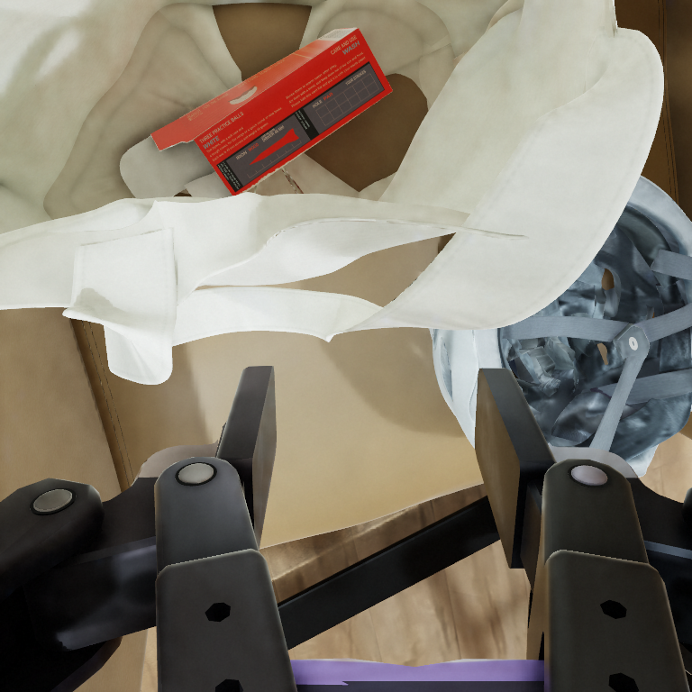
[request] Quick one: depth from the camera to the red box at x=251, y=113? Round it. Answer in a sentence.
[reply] The camera sees the red box at x=251, y=113 at a depth of 41 cm.
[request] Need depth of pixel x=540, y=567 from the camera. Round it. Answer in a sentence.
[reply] Pixel x=540, y=567 is at a depth of 8 cm.
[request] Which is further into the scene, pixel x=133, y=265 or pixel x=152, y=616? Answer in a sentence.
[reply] Looking at pixel x=133, y=265 and pixel x=152, y=616, the one further back is pixel x=133, y=265.
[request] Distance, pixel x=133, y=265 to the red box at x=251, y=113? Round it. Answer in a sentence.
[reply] The distance of pixel x=133, y=265 from the red box at x=251, y=113 is about 26 cm.
